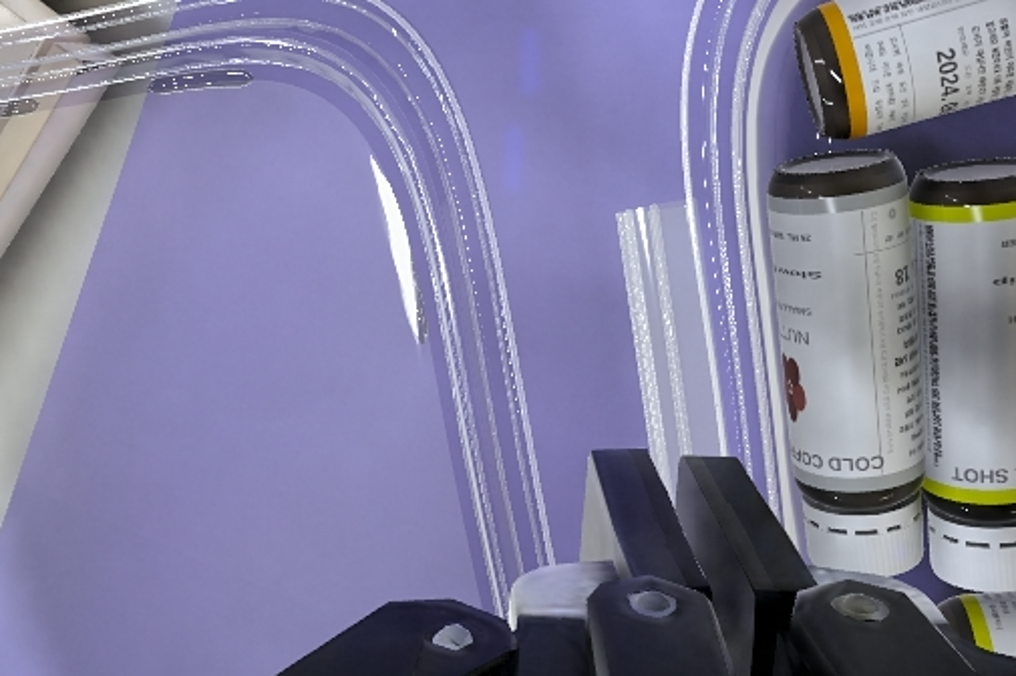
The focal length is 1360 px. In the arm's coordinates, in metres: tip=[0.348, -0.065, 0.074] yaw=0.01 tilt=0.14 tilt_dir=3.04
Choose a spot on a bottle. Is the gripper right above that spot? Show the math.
Bottle: pixel (829, 260)
Where the gripper would land: (630, 306)
Offset right in the picture ≈ 0.032 m
Offset up in the picture ≈ 0.017 m
Picture right, in the arm's axes = (cos(yaw), sin(yaw)) = (cos(0.01), sin(0.01)) = (1.000, 0.010)
Picture up, in the arm's axes = (-sin(yaw), cos(yaw)) = (-0.010, 1.000)
Move = offset right * picture right + offset up * picture up = 0.032 * (1.000, 0.010) + 0.017 * (-0.010, 1.000) = (0.032, 0.017) m
Target = tip + move = (0.348, -0.065) + (0.032, 0.017) = (0.380, -0.048) m
Distance to move = sqrt(0.032^2 + 0.017^2) = 0.036 m
Lined up (within 0.02 m)? 0.036 >= 0.02, so no
